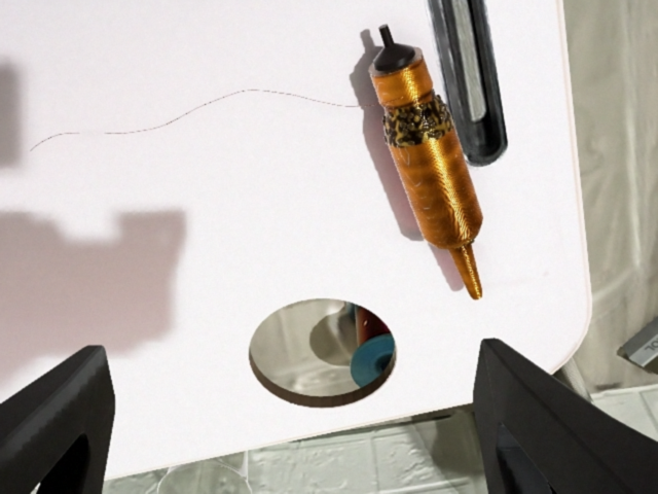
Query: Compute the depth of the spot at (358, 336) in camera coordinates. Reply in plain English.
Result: It's roughly 25.4 inches from the lens.
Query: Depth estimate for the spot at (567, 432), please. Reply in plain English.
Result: Around 3.2 inches.
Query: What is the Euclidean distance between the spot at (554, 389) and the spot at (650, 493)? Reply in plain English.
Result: I get 1.0 inches.
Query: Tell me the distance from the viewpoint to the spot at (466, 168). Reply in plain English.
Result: Approximately 11.5 inches.
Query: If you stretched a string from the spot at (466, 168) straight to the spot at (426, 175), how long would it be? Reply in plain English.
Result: That's roughly 0.8 inches.
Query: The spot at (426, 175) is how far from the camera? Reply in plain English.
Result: I'd estimate 11.2 inches.
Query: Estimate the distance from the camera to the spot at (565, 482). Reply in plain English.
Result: Looks like 3.2 inches.
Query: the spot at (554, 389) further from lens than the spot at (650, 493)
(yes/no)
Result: yes
